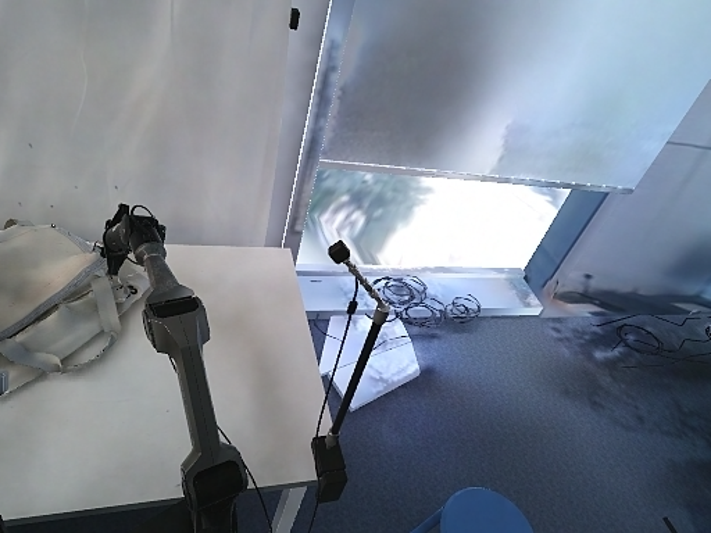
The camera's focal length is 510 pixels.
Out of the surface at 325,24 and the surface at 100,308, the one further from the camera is the surface at 325,24.
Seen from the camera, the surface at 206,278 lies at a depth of 4.6 feet.
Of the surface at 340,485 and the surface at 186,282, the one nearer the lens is the surface at 340,485.
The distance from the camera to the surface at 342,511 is 5.9 feet.
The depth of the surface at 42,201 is 4.4 feet.
